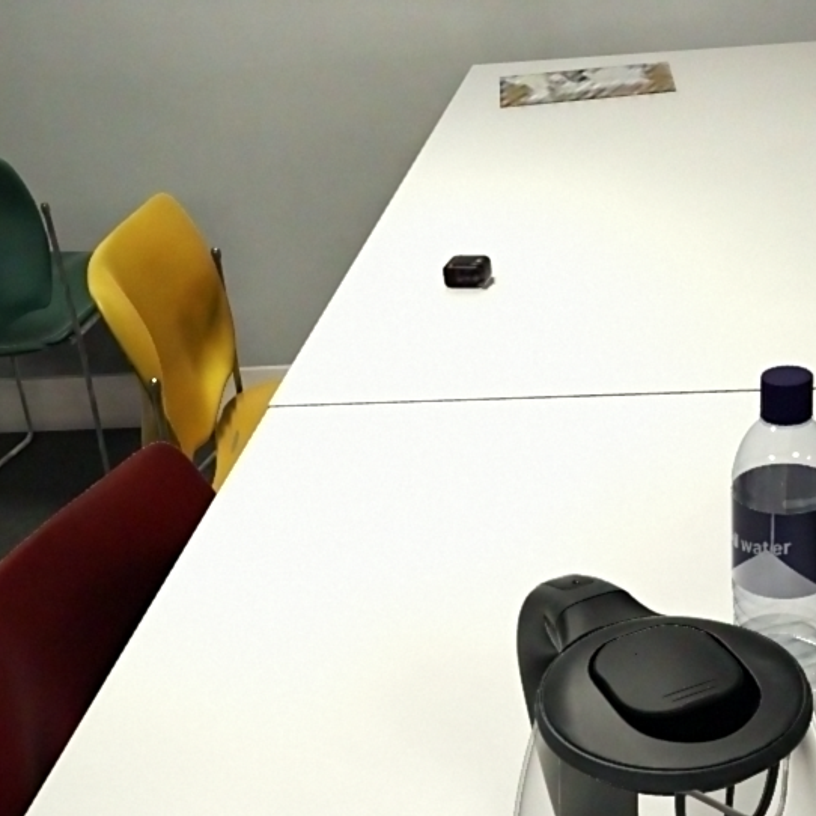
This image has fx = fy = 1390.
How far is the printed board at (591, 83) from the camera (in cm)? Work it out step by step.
Physical size ≈ 29.8 cm
Edges: (499, 92), (672, 76)
Size in the image = √((672 − 499)² + (92 − 76)²) = 174 px
Distance from the camera = focal length × physical size / size in the image = 1390 × 29.8 / 174 = 238.1 cm
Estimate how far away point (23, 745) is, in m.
1.018
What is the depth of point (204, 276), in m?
1.991
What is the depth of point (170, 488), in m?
1.244
